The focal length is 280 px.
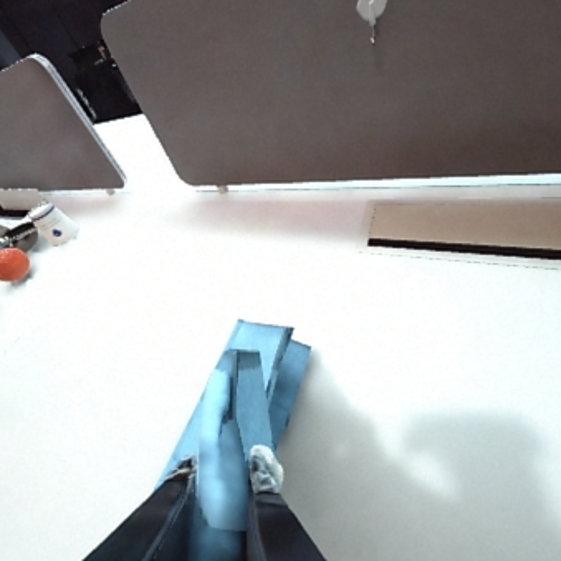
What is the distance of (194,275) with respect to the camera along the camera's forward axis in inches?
17.52

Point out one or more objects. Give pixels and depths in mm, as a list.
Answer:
- red orange fruit (12,258): 518 mm
- paper cup (55,220): 580 mm

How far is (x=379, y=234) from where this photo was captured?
416 millimetres

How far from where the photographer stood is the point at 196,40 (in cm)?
35.1

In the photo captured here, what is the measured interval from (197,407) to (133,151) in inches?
39.76

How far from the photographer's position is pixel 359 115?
0.383 metres

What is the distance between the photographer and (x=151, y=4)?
32.6 centimetres

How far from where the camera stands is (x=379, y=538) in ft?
0.782

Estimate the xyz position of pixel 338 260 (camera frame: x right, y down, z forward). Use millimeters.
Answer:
(71, -36, 402)

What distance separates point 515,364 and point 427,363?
6.7 centimetres

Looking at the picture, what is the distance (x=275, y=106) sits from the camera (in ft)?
1.319

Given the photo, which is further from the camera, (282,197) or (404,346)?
(282,197)

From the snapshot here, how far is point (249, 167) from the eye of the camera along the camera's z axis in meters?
0.510

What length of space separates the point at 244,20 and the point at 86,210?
2.117 ft

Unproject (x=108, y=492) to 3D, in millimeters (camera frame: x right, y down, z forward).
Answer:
(-174, 201, 284)

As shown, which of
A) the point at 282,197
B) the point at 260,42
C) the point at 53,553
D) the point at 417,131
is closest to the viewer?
the point at 53,553

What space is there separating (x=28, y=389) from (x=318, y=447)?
0.400 m

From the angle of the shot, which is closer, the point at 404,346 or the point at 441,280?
the point at 404,346
